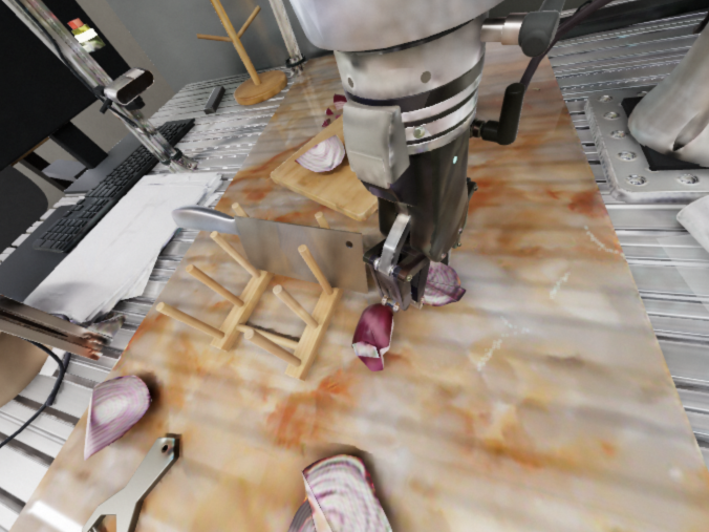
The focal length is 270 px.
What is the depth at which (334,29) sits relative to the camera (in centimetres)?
9.6

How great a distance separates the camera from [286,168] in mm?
507

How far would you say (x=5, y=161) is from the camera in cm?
61.6

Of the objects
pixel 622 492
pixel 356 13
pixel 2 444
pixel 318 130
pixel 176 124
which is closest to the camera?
pixel 356 13

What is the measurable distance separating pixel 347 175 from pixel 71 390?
1.592 feet

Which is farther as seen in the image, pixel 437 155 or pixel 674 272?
pixel 674 272

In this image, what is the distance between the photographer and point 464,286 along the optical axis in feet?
1.00

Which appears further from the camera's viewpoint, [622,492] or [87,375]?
[87,375]

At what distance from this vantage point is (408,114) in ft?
0.40

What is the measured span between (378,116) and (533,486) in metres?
0.28

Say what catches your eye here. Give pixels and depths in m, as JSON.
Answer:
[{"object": "white paper sheets", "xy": [102, 272], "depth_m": 0.480}, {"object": "metal peeler", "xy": [162, 461], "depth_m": 0.282}, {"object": "wooden rack", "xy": [330, 297], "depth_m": 0.326}]

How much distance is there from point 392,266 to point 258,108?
0.74m

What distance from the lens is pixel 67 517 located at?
28.6 cm

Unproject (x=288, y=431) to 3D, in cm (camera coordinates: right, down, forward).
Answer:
(-6.3, 16.4, 27.2)

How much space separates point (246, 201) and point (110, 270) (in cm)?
25.0

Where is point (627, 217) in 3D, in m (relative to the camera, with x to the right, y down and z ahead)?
(0.315, -0.056, 0.297)

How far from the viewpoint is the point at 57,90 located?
0.68 m

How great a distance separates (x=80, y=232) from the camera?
574 mm
